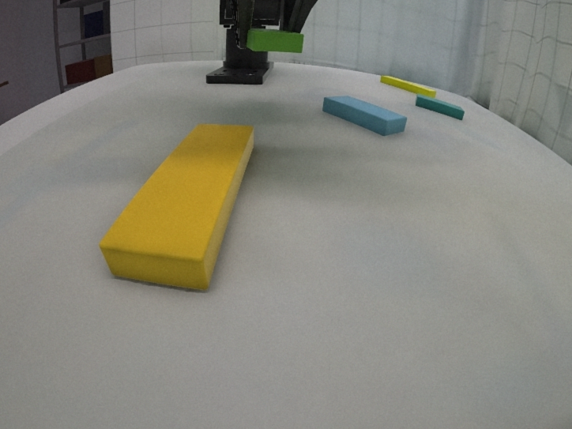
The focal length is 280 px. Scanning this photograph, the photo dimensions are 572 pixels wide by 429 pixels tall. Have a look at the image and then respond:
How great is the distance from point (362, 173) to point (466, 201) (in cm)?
5.7

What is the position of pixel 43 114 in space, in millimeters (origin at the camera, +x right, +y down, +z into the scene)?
(-273, -113, 219)

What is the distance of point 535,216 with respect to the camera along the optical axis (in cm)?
11.9

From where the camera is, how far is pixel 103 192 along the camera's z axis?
0.344ft

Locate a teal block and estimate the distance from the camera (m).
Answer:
(448, 110), 0.286 m

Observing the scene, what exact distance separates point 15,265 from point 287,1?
0.717 ft

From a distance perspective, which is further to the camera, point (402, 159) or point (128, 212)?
point (402, 159)

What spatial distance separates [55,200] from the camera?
97 millimetres

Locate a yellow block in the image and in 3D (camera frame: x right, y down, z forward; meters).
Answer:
[386, 80], at (0.173, -0.230, 0.424)

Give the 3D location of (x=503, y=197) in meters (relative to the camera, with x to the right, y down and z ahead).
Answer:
(0.130, -0.010, 0.133)

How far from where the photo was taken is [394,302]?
7.2cm

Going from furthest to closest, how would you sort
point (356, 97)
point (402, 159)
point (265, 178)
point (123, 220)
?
point (356, 97)
point (402, 159)
point (265, 178)
point (123, 220)

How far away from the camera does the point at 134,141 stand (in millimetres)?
151

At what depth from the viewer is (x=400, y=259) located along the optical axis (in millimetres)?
87

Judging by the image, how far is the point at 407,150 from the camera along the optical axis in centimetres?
16.9

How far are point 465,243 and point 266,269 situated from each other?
0.078 m

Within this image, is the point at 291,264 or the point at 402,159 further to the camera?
the point at 402,159

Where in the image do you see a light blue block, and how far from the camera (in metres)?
(350, 108), 0.198 metres

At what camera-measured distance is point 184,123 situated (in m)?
0.177

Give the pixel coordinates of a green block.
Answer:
(292, 39)

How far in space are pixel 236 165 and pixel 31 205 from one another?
10.1cm
